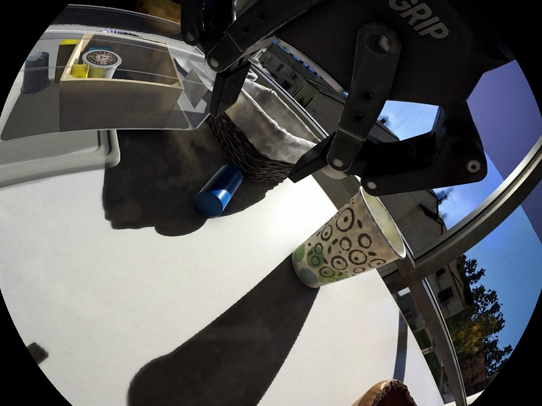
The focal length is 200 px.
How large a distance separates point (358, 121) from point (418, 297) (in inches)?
24.27

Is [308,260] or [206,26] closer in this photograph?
[206,26]

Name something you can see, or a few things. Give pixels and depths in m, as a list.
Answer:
- patterned paper cup (336,259): 0.180 m
- blue cylinder (210,204): 0.179 m

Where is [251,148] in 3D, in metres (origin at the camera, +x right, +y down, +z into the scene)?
(-0.024, -0.065, 0.229)

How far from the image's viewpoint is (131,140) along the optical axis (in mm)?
175

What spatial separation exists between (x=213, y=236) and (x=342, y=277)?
142 millimetres

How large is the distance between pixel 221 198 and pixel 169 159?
0.086 metres

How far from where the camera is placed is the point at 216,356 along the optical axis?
11.1cm

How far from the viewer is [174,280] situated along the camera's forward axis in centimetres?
13.1

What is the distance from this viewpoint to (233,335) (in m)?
0.131

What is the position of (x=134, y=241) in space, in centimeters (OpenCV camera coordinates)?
(-10.7, 3.0, 12.6)

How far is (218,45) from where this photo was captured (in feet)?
0.202

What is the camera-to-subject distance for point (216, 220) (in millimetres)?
194

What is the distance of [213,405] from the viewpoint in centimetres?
8.1

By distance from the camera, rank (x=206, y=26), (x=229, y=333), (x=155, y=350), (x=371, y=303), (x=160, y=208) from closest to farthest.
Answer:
(x=206, y=26)
(x=155, y=350)
(x=229, y=333)
(x=160, y=208)
(x=371, y=303)

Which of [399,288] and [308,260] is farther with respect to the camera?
[399,288]

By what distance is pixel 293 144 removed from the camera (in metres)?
0.223

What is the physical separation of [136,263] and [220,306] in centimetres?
7.6
